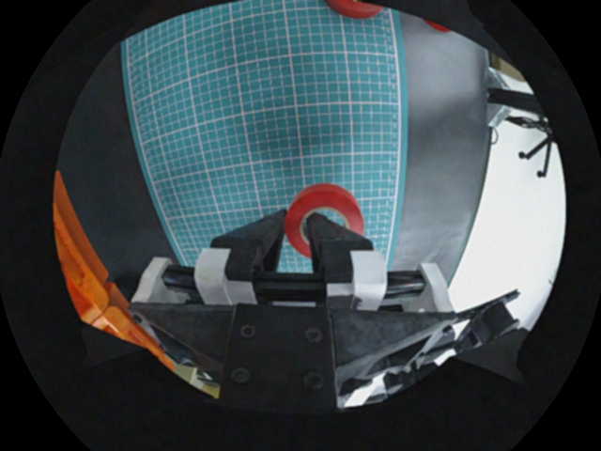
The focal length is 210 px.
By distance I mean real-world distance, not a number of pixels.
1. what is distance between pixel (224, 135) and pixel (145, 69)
Around 13.0 cm, point to point.
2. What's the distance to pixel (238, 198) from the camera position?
It's 22.0 cm away.
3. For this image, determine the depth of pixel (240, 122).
17.9 cm.
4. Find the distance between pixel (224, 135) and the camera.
Looks like 18.5 cm.
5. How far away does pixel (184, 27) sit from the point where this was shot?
12.1 cm from the camera.
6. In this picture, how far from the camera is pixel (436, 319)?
Depth: 6.6 cm.
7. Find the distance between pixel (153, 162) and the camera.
Approximately 19.5 cm.
